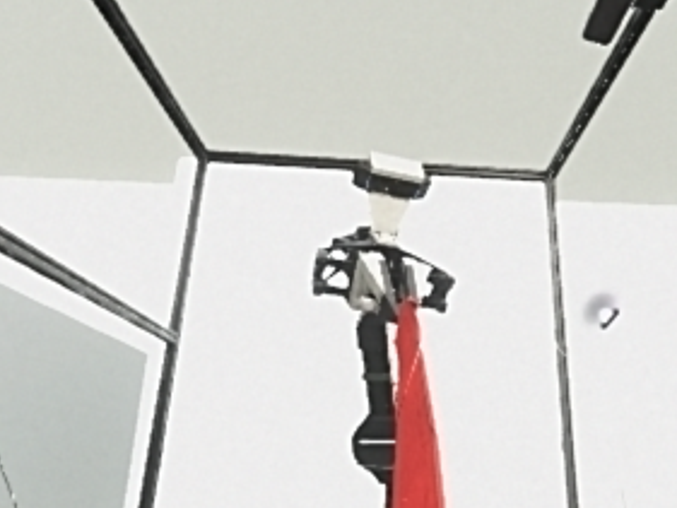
[request] Camera-to-spot at pixel (564,398) range?
[reply] 30.8 in.
[request] So which is further, the spot at pixel (343,292) or the spot at pixel (473,174)?
[reply] The spot at pixel (473,174).
[request] what depth is the spot at pixel (605,30) at
[reply] 16.5 in.
[request] I wonder if the spot at pixel (557,333) is further away from the camera than the spot at pixel (377,347). Answer yes or no.
[reply] Yes.
[request] the depth at the spot at pixel (369,398)?
[reply] 25.2 in.
[request] Distance between the spot at pixel (557,333) and the spot at pixel (343,292) please
[reply] 21.2 in.
